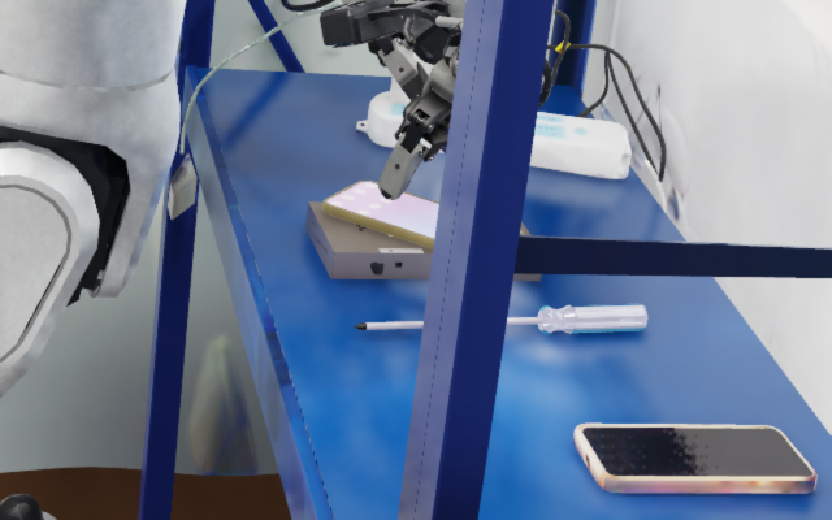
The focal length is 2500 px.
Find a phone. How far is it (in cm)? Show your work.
Location: (755, 463)
Edge pixels: (581, 457), (805, 459)
Size in pixels = sqrt((805 - 581)**2 + (459 - 457)**2) = 224 px
Physical size ~ 16.4 cm
Distance = focal length * physical size / size in pixels = 2500 * 16.4 / 224 = 183.0 cm
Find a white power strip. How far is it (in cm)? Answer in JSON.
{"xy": [589, 138], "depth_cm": 230.2}
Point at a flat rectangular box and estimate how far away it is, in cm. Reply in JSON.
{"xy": [352, 261], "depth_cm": 200.5}
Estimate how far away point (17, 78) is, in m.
1.830
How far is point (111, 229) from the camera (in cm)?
195.0
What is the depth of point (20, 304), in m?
1.897
